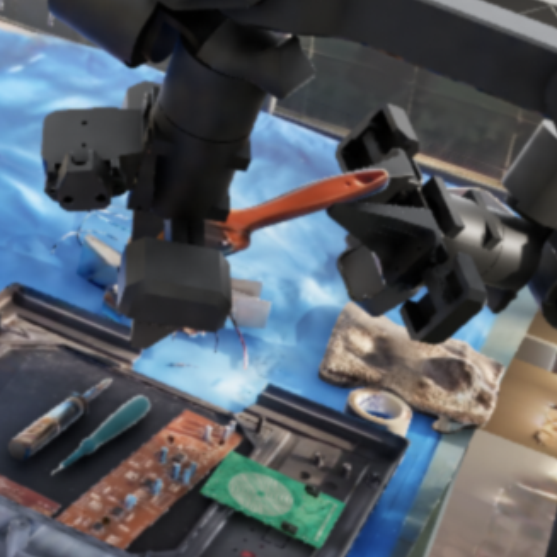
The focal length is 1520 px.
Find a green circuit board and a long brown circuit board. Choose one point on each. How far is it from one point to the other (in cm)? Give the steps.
Green circuit board: pixel (292, 503), depth ≈ 111.6 cm
Long brown circuit board: pixel (183, 462), depth ≈ 113.4 cm
Offset in the image plane ≈ 8.6 cm
Depth offset = 113.4 - 111.6 = 1.8 cm
Total distance = sqrt(offset in the image plane^2 + depth offset^2) = sqrt(8.6^2 + 1.8^2) = 8.8 cm
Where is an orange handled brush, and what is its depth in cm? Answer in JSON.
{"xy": [273, 212], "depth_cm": 103.8}
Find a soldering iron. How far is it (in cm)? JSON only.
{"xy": [80, 406], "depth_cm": 114.4}
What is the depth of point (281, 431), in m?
1.206
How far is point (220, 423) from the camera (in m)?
1.200
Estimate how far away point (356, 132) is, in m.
1.148
